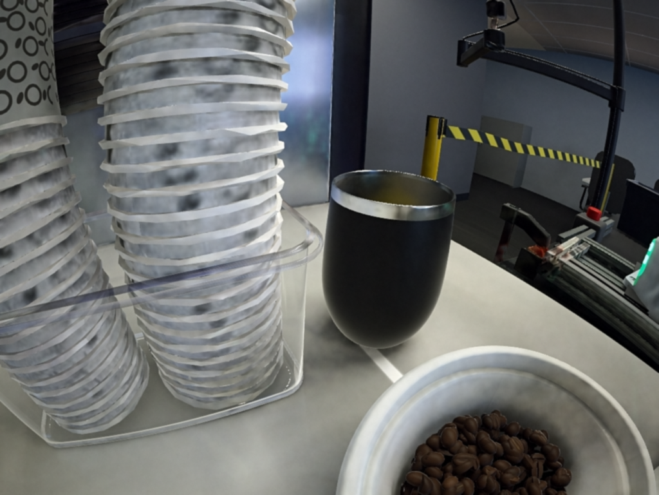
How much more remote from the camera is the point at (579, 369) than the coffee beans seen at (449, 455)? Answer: Estimated 0.059 metres.
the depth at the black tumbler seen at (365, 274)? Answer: Estimated at 0.162 metres.
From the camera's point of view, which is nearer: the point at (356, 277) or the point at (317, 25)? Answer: Going with the point at (356, 277).
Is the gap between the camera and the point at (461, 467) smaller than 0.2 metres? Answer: yes
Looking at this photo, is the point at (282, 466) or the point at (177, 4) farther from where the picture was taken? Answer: The farther one is the point at (282, 466).
